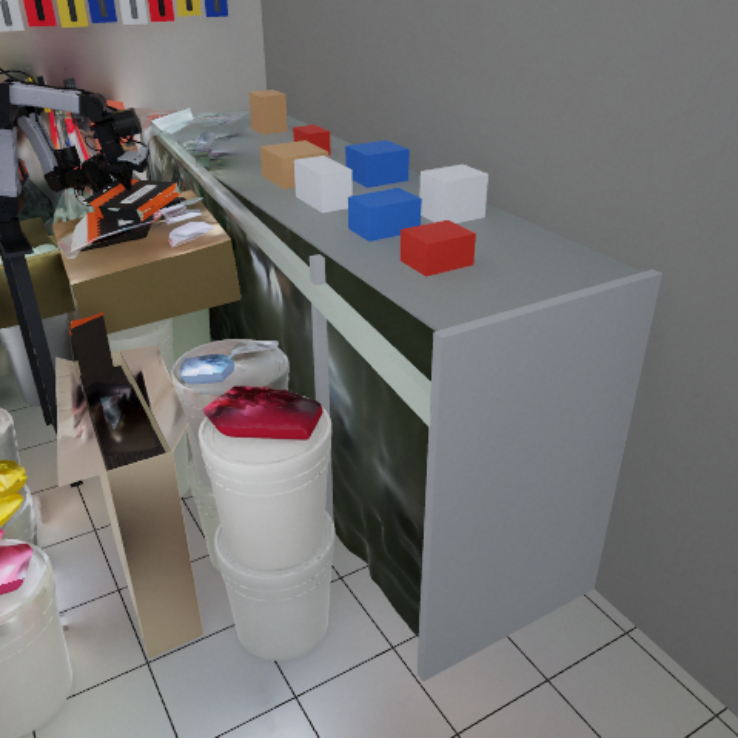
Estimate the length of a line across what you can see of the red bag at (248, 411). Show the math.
True size ≈ 29.4 cm
Opposite edges: (203, 409), (320, 416)
Apparent size = √((320 - 203)² + (416 - 409)²) = 117 px
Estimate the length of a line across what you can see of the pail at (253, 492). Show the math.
True size ≈ 27.6 cm
Opposite edges: (214, 496), (326, 485)
Apparent size = √((326 - 214)² + (496 - 485)²) = 113 px
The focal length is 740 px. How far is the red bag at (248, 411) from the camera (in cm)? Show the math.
Distance from the camera = focal length × true size / apparent size = 740 × 29.4 / 117 = 185.9 cm
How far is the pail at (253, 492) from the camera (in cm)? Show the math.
Distance from the camera = focal length × true size / apparent size = 740 × 27.6 / 113 = 180.7 cm
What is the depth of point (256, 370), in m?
2.098
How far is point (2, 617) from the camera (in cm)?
171.2
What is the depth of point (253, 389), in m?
1.911
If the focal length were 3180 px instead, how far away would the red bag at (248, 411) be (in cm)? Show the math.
Distance from the camera = focal length × true size / apparent size = 3180 × 29.4 / 117 = 799.1 cm
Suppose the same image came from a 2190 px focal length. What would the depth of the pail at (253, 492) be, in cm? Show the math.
Distance from the camera = focal length × true size / apparent size = 2190 × 27.6 / 113 = 534.9 cm
